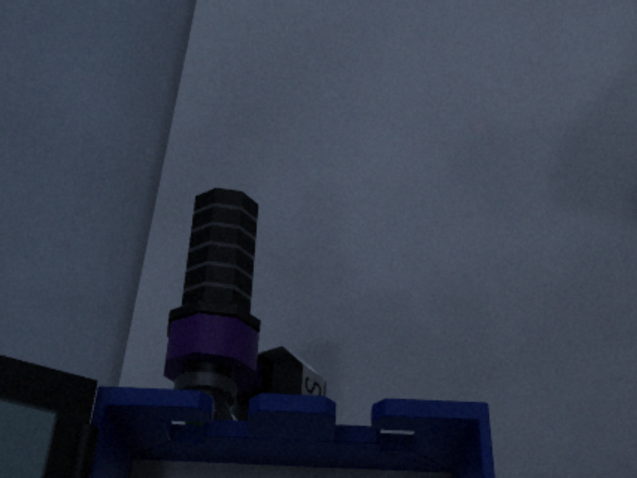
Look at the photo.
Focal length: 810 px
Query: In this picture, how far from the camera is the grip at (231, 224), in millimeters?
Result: 281 mm
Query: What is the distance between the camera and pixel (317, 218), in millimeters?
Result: 480 mm
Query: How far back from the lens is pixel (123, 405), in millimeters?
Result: 204 mm
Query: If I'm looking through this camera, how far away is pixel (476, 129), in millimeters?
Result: 443 mm
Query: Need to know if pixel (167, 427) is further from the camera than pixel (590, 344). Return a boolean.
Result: false
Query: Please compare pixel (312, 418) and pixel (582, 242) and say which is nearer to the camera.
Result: pixel (312, 418)
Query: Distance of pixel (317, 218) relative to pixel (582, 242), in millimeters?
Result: 164 mm
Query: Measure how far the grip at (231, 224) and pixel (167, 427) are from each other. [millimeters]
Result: 84 mm
